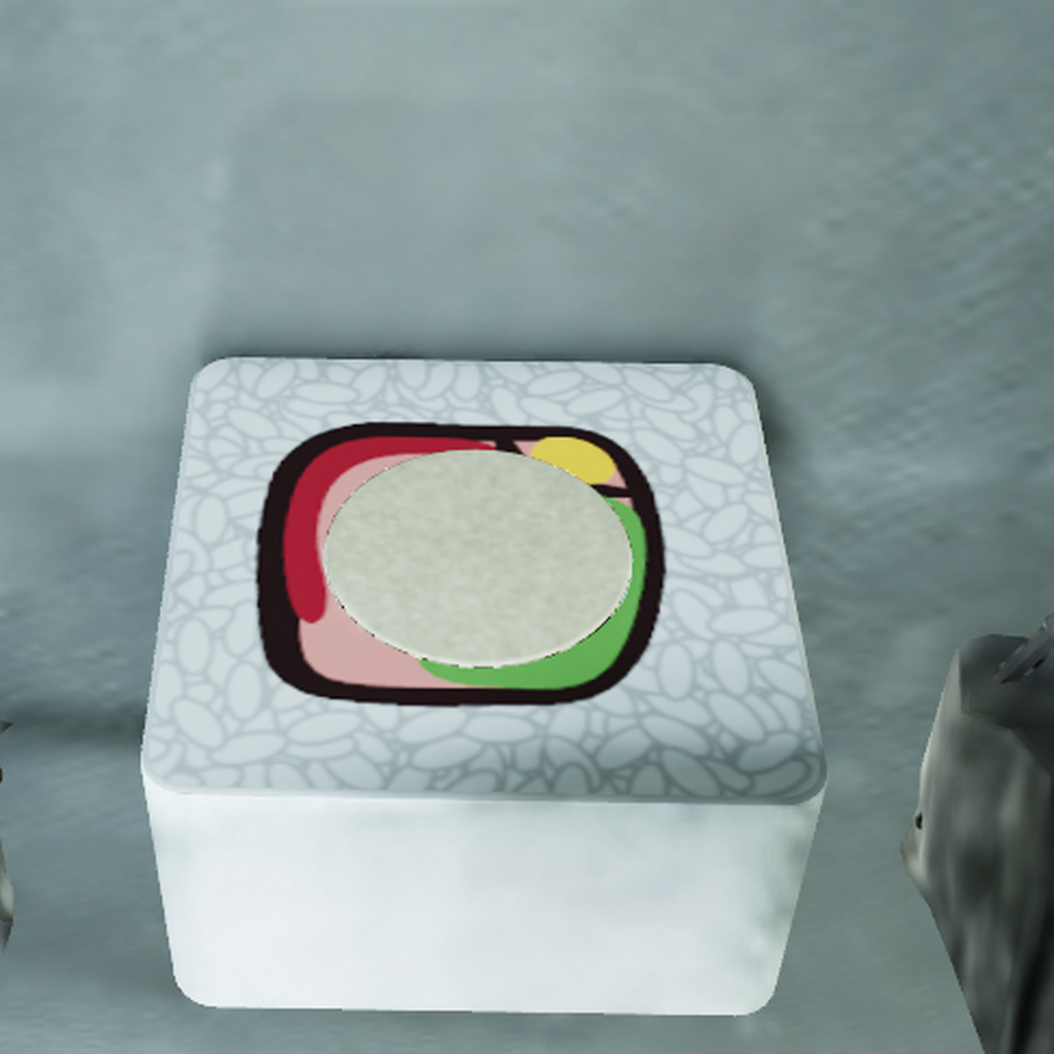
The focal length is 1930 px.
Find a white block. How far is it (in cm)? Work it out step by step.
Pixel: (529, 756)
Edges: (151, 681), (811, 690)
Size in pixels = sqrt((811 - 151)**2 + (690 - 681)**2) = 660 px
Real size ~ 3.7 cm
Distance from the camera = focal length * real size / size in pixels = 1930 * 3.7 / 660 = 10.8 cm
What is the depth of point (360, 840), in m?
0.106
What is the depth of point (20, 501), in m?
0.140
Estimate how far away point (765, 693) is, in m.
0.108
